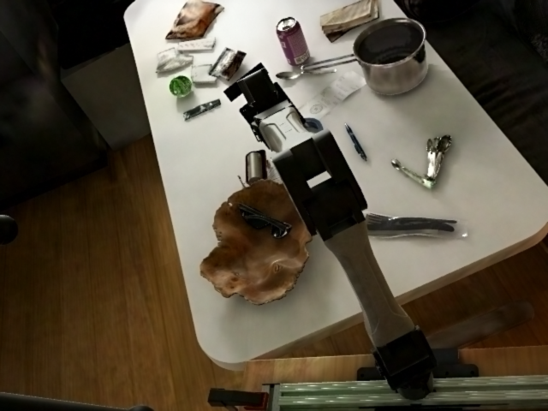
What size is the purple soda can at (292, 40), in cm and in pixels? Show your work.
Physical size ≈ 13.0 cm
Edge pixels: (284, 18), (301, 64)
Size in pixels = √((301 - 284)² + (64 - 18)²) = 49 px
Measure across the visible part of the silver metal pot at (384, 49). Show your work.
Physical size ≈ 16.3 cm
Edge pixels: (356, 37), (390, 95)
Size in pixels = √((390 - 356)² + (95 - 37)²) = 67 px
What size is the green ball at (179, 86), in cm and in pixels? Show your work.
Physical size ≈ 6.2 cm
Edge pixels: (169, 86), (191, 86)
Size in pixels = 191 - 169 = 22 px
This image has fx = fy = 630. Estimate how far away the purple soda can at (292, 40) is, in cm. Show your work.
Distance from the camera = focal length × physical size / size in pixels = 630 × 13.0 / 49 = 167.1 cm
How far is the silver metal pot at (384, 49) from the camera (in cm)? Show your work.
Distance from the camera = focal length × physical size / size in pixels = 630 × 16.3 / 67 = 153.3 cm
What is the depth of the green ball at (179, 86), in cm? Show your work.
Distance from the camera = focal length × physical size / size in pixels = 630 × 6.2 / 22 = 177.5 cm
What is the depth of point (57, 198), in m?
2.904
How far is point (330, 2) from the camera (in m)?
1.853
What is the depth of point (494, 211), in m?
1.235
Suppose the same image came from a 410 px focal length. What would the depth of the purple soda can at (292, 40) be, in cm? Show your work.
Distance from the camera = focal length × physical size / size in pixels = 410 × 13.0 / 49 = 108.8 cm
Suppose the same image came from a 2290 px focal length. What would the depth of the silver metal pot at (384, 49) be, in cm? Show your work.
Distance from the camera = focal length × physical size / size in pixels = 2290 × 16.3 / 67 = 557.1 cm
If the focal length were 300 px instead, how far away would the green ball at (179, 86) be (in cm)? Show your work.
Distance from the camera = focal length × physical size / size in pixels = 300 × 6.2 / 22 = 84.5 cm
